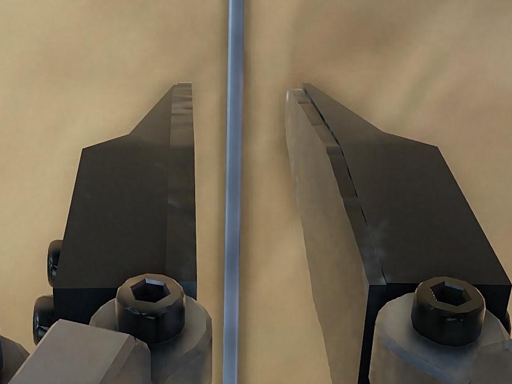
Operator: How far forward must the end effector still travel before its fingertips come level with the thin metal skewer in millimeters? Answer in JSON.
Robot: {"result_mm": 9}
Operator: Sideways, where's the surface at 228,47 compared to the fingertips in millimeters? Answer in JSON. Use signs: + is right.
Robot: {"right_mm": -1}
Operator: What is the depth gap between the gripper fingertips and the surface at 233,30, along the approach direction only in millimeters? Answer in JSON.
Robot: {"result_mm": 10}
